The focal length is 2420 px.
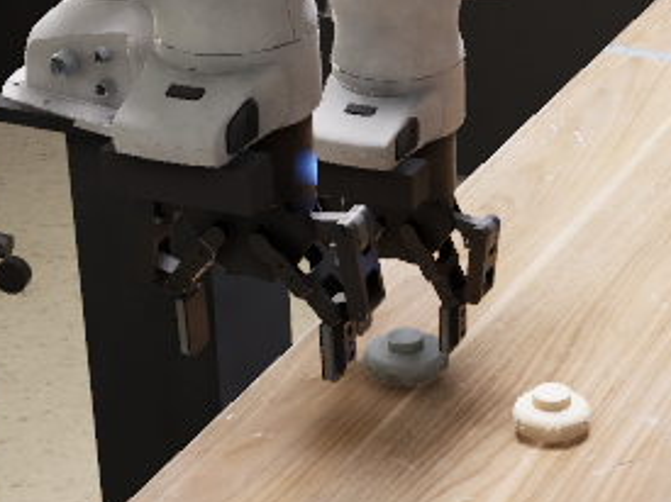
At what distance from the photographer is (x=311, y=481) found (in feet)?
5.209

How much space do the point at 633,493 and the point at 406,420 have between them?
17.5cm

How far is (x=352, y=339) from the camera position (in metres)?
1.362

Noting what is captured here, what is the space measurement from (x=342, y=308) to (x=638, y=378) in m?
0.410

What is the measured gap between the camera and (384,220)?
5.449 ft

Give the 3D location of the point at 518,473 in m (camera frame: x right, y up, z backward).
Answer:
(0.120, -0.146, -1.587)

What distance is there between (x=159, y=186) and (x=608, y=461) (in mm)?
458

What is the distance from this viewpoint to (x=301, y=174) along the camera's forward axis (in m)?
1.315

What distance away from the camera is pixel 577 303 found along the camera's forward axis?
1794mm

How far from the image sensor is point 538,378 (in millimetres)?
1696

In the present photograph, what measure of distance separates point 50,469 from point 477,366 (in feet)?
5.346

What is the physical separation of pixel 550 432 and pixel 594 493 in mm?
65

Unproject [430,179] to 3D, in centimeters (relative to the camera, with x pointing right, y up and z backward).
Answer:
(6.3, 4.8, -162.0)

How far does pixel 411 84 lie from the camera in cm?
157.7

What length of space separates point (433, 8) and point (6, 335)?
213.1 cm

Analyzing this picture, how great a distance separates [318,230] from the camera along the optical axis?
4.362ft

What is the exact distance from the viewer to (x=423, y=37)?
1.570m

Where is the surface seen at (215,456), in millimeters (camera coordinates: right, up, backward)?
(-80, -138, -1619)
